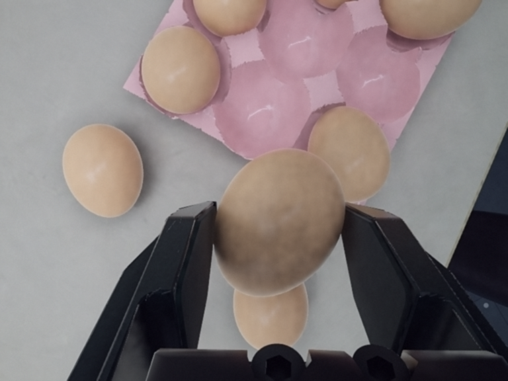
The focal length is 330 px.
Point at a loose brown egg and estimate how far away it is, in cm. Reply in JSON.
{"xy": [268, 204], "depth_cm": 8.9}
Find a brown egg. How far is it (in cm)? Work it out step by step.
Position in the image: (112, 160)
Endpoints: (88, 125), (119, 216)
Apparent span = sqrt((119 - 88)^2 + (216 - 125)^2) = 96 px
True span: about 5.0 cm
Distance from the camera = focal length * true span / apparent span = 330 * 5.0 / 96 = 17.2 cm
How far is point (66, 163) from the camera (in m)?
0.164
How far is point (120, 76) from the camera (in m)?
0.204
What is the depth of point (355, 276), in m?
0.093
